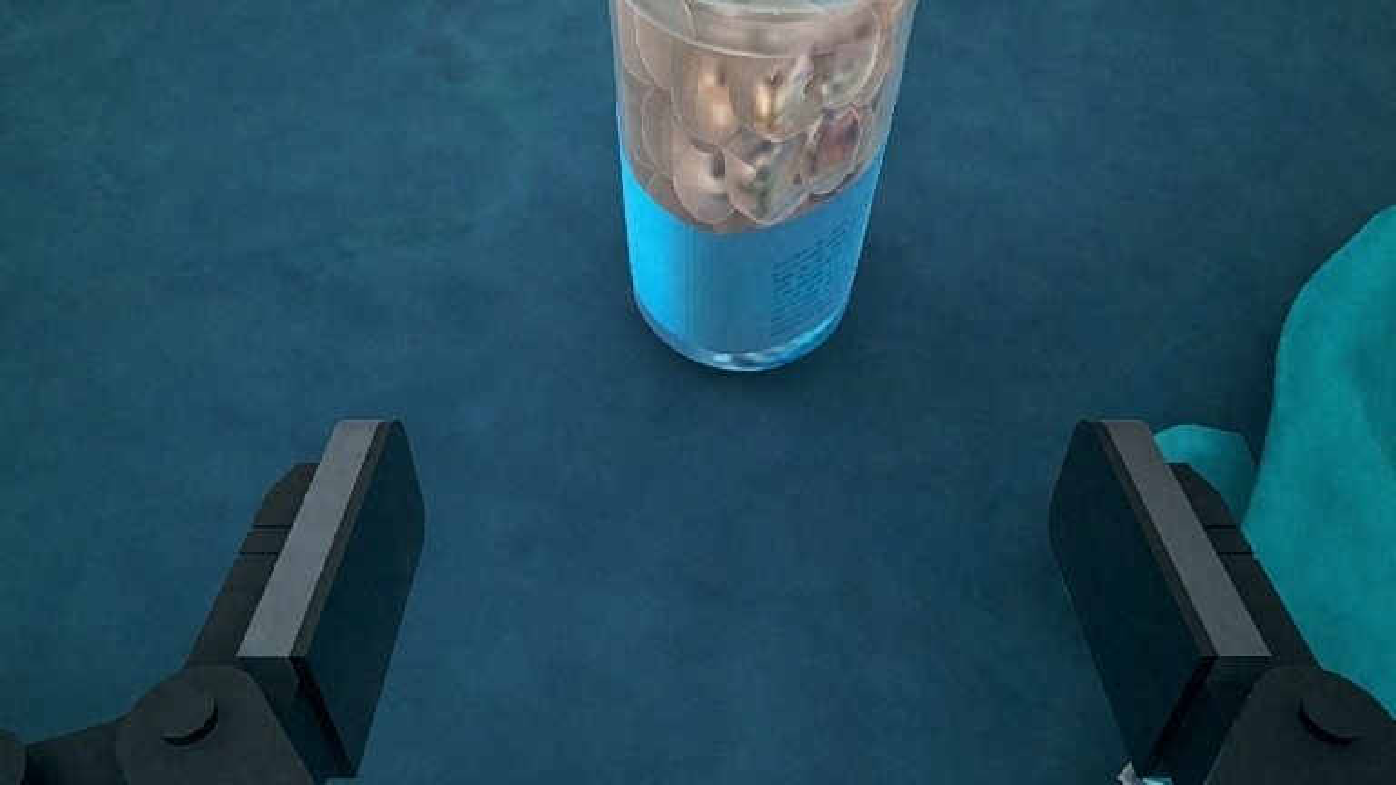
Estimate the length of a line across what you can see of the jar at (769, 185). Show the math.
True size ≈ 4.7 cm
Opposite edges: (623, 185), (875, 185)
Apparent size = 875 − 623 = 252 px
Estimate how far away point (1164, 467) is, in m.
0.11
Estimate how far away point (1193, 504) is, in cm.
11.4
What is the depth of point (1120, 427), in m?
0.12
